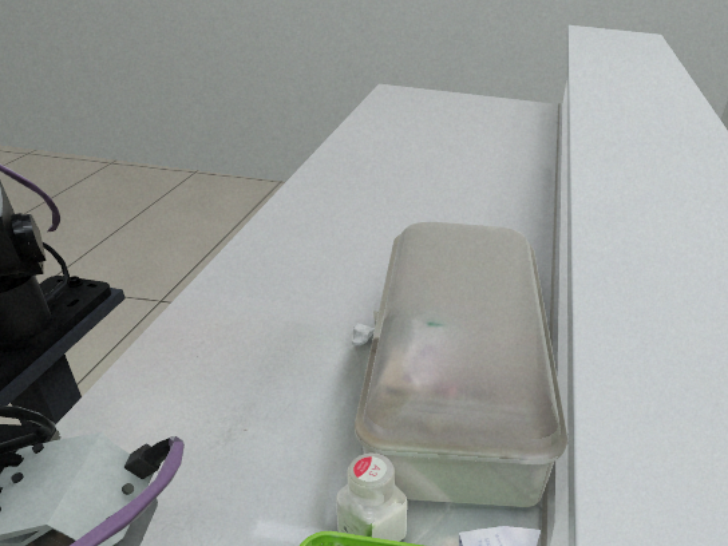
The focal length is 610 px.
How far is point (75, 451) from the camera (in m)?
0.31
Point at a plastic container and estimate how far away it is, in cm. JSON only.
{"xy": [451, 295], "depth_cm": 51.2}
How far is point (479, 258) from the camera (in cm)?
56.5
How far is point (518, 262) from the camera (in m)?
0.57
